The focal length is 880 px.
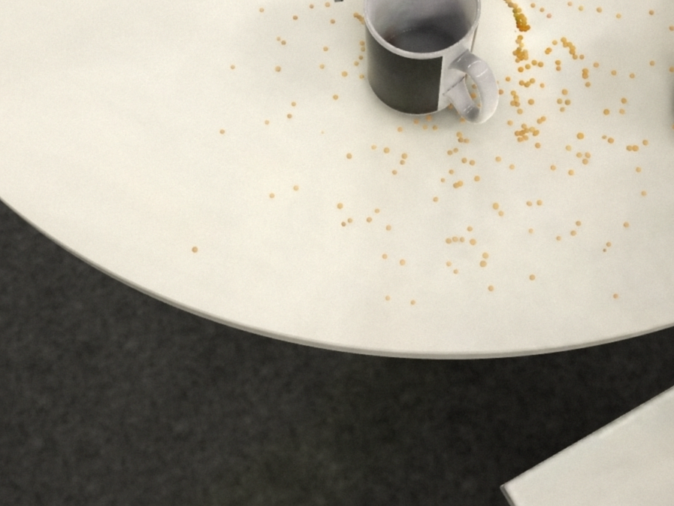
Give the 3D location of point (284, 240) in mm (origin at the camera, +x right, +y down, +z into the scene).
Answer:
(-43, -10, 717)

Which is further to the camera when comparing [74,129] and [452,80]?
[74,129]

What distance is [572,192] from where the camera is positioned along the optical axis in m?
0.717

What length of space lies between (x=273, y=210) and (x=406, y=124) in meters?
0.135

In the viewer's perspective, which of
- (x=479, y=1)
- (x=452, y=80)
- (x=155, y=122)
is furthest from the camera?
(x=155, y=122)

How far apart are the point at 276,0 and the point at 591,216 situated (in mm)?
333

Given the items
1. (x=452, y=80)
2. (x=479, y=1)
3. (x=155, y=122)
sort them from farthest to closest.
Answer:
(x=155, y=122) → (x=452, y=80) → (x=479, y=1)

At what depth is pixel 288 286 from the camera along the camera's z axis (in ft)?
2.314

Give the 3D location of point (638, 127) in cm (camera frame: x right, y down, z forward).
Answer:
(24.9, -10.4, 73.1)

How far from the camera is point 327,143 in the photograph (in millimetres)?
740

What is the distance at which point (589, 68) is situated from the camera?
0.749 metres

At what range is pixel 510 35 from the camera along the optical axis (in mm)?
762

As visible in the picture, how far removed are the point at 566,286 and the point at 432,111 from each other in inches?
7.10

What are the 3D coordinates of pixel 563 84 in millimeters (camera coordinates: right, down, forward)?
(192, -142, 746)

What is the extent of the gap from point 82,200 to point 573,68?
43.0 centimetres

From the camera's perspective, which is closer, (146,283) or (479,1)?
(479,1)

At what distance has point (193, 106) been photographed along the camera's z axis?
75.6 centimetres

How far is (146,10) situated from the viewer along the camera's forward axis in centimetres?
78.7

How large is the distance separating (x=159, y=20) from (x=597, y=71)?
15.14 inches

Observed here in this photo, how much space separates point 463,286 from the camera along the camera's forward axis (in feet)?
2.292

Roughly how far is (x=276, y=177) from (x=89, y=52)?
0.209 m

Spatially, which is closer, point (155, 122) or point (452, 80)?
point (452, 80)

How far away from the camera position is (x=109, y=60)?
77.4 centimetres
